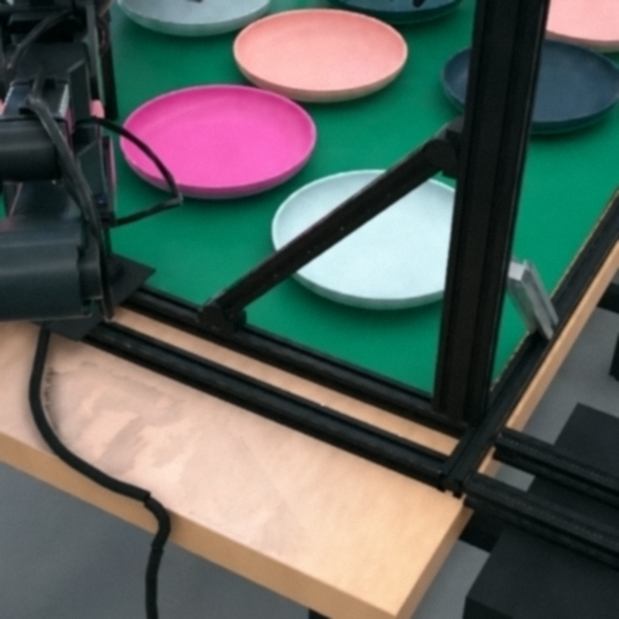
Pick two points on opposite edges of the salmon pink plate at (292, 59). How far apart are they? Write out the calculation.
Physical size ≈ 19.7 cm
Opposite edges: (234, 55), (405, 55)
Apparent size = 405 − 234 = 171 px
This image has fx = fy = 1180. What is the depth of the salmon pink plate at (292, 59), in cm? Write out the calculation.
Depth = focal length × physical size ÷ apparent size = 1180 × 19.7 ÷ 171 = 135.9 cm
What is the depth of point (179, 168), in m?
1.19
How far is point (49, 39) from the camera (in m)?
0.94
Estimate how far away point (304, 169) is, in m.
1.20
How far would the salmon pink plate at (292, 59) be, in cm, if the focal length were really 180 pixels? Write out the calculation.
Depth = focal length × physical size ÷ apparent size = 180 × 19.7 ÷ 171 = 20.7 cm
